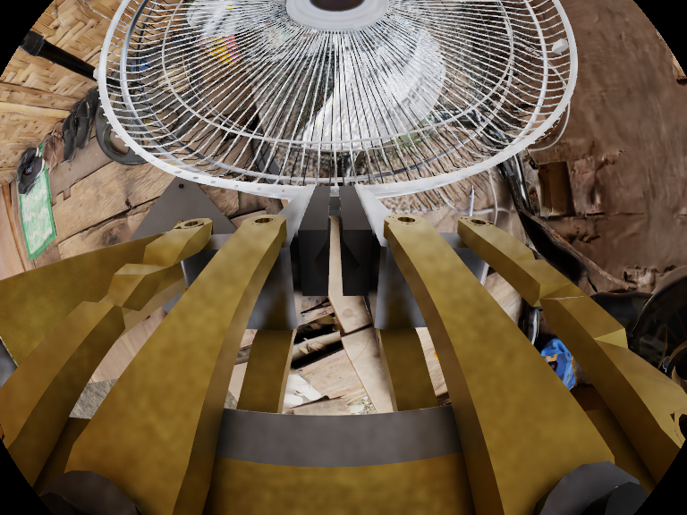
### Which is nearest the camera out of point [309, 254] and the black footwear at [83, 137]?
point [309, 254]

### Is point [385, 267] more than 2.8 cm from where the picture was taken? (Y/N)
Y

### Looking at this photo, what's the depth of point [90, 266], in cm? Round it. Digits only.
34

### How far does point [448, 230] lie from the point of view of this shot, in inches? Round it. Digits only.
14

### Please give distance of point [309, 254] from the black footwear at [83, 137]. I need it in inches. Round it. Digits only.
53

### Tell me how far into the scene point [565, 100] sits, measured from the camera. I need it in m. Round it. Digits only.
0.13

